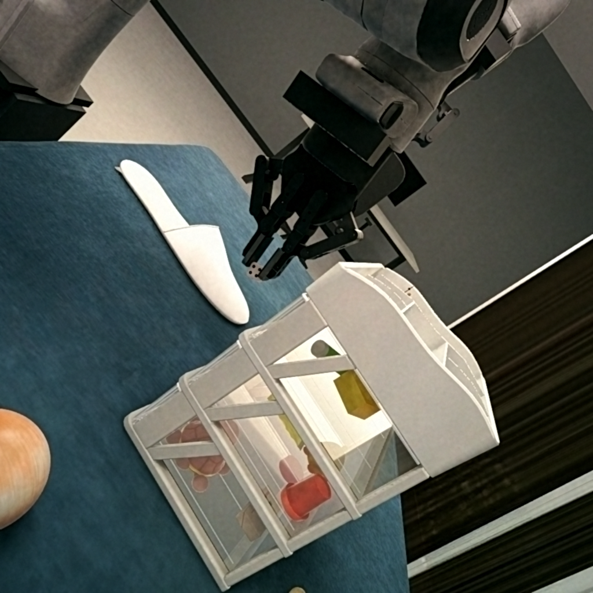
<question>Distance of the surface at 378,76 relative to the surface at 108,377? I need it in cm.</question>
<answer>33.2 cm.</answer>
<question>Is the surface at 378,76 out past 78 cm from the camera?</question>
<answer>No.</answer>
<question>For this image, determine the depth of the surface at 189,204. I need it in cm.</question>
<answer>83.1 cm.</answer>
